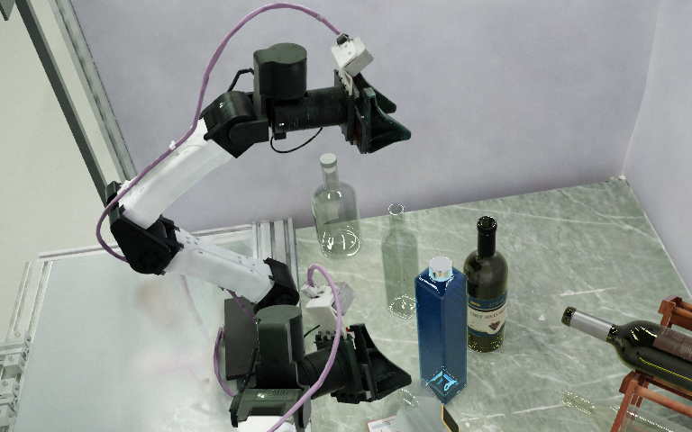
the clear empty glass bottle at pixel (395, 238) depth value: 133 cm
camera range to the blue square bottle at pixel (436, 347): 123 cm
camera-nearest of the dark green wine bottle at pixel (644, 346) and the surface at (174, 113): the dark green wine bottle at pixel (644, 346)
the surface at (267, 334) camera range: 94 cm
farther from viewpoint the surface at (302, 82) vs the surface at (542, 264): the surface at (542, 264)
distance from the blue square bottle at pixel (436, 347) to the surface at (176, 125): 65 cm
